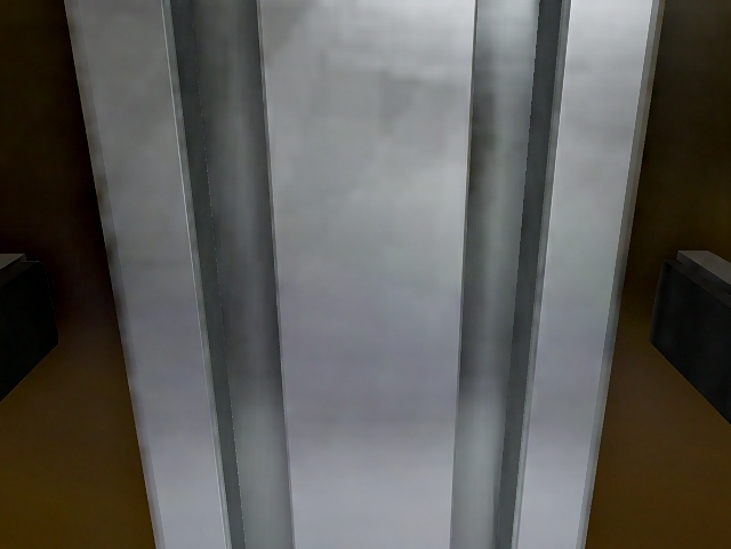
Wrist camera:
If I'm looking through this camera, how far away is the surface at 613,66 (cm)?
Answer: That's 6.1 centimeters.
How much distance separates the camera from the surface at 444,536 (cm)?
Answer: It's roughly 8.2 centimeters from the lens.
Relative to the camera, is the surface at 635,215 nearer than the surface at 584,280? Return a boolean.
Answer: False
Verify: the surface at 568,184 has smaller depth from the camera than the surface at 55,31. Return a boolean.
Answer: True
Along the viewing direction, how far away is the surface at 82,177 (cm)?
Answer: Looks like 9.4 centimeters.
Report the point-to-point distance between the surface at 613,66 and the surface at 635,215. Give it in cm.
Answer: Close to 4.2 centimeters.
